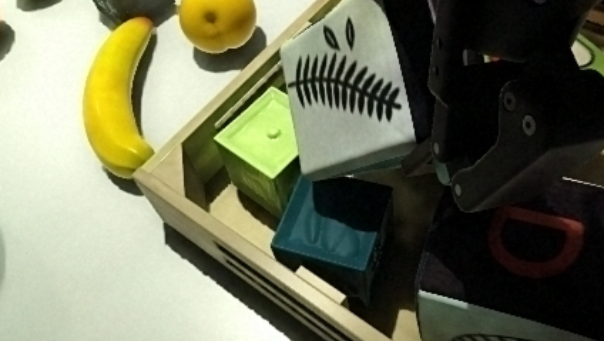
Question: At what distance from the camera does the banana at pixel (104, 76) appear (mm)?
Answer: It's about 430 millimetres away.

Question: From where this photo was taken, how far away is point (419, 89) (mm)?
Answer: Close to 252 millimetres.

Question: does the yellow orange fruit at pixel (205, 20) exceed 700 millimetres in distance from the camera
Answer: nope

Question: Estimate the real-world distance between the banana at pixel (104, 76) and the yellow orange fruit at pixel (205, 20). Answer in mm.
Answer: Approximately 87 millimetres.

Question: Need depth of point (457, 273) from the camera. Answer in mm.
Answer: Looks like 249 millimetres.

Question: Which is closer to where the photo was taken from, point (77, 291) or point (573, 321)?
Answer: Looks like point (573, 321).

